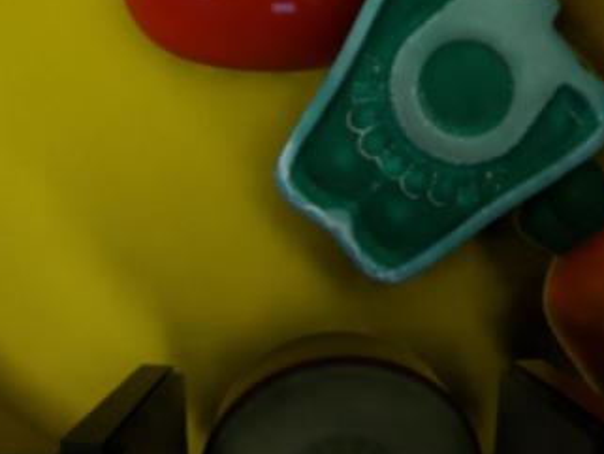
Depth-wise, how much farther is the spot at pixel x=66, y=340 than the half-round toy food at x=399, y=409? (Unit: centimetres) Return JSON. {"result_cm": 2.2}
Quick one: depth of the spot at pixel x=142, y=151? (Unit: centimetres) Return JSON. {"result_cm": 11.8}
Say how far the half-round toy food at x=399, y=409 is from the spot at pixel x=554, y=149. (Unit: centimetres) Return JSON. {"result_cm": 5.2}
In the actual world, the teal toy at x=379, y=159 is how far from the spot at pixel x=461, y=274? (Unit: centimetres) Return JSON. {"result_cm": 3.2}
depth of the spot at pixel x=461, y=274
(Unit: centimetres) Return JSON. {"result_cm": 11.8}
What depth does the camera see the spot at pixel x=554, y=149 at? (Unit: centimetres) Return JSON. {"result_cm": 9.8}
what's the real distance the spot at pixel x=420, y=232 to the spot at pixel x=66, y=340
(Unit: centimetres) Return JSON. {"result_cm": 7.5}
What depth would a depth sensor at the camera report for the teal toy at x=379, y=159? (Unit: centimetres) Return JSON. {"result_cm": 10.3}
